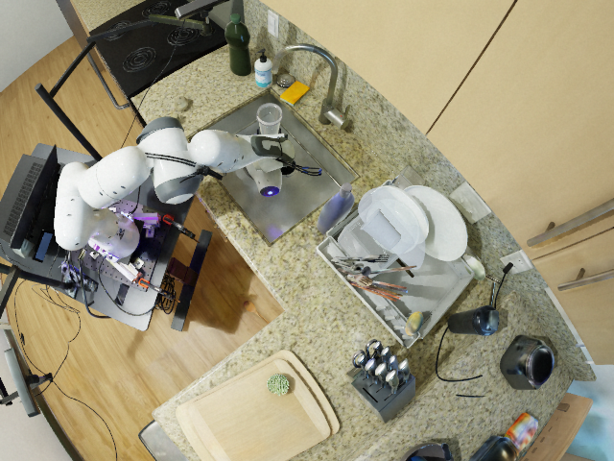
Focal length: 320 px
The z-distance from the camera to the clear container at 271,113 is 48.7in.
Comparing how far the green round scrubber at 273,383 and the hand soap bottle at 267,78 are from the camera, the farther is the hand soap bottle.
Out of the wooden cutting board at 189,426 and the point at 156,135, the one further from the camera is the wooden cutting board at 189,426.
